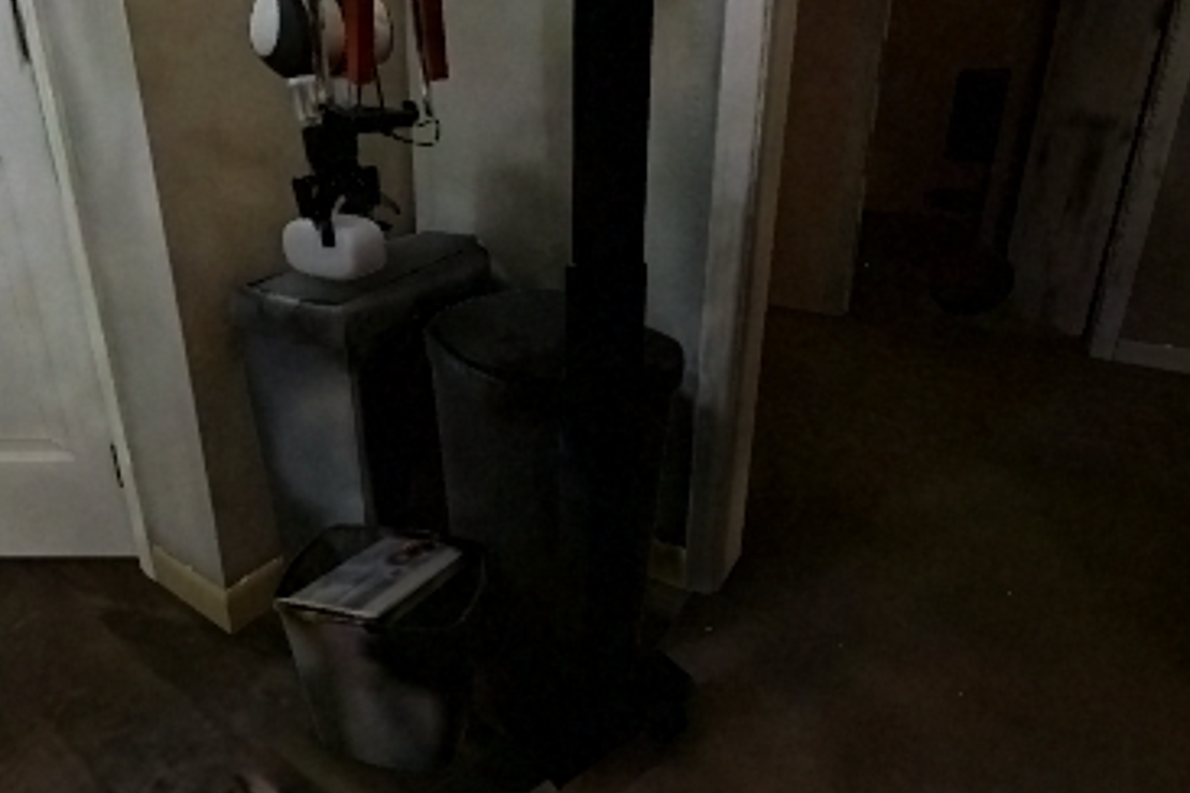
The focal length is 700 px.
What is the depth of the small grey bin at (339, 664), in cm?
92.1
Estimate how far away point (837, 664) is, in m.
1.13
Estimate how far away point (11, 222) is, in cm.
119.7
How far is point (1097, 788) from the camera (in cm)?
92.6
